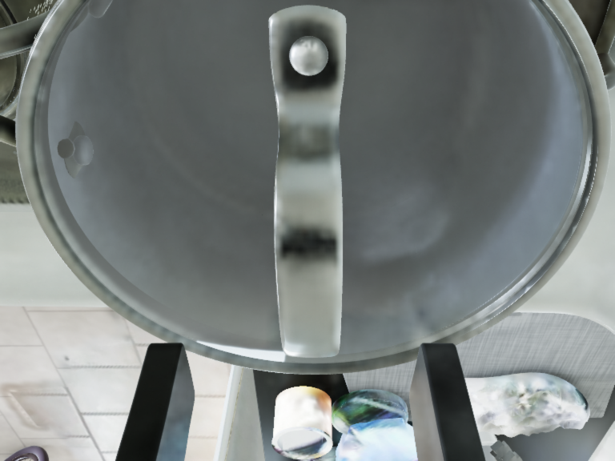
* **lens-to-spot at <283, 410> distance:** 748 millimeters
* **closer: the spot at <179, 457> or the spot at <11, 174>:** the spot at <179, 457>
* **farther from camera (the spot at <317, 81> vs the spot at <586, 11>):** the spot at <586, 11>
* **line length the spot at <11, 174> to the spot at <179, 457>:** 295 millimeters
